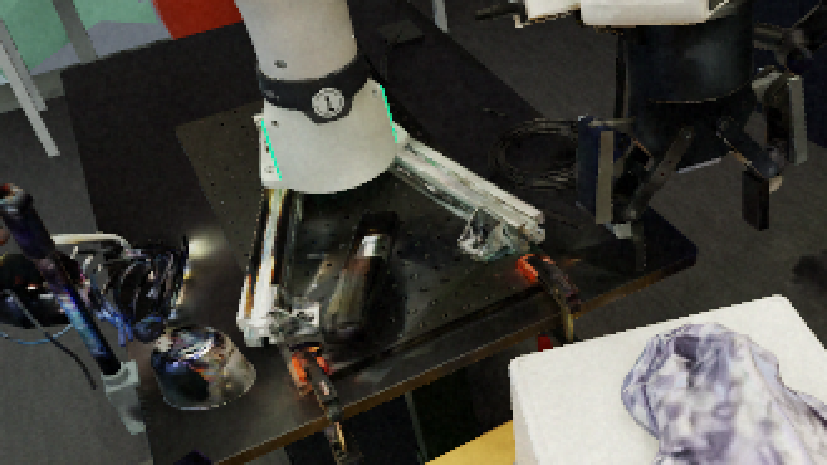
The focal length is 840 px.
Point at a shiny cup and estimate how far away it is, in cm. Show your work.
Location: (207, 378)
Endpoints: (186, 326), (218, 406)
Size in the image = sqrt((218 - 186)^2 + (406 - 326)^2) = 86 px
True size: about 8.5 cm
Depth = focal length * true size / size in the image = 840 * 8.5 / 86 = 83.0 cm
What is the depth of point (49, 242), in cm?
73.6
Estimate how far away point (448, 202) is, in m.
1.008
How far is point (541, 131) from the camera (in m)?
1.147
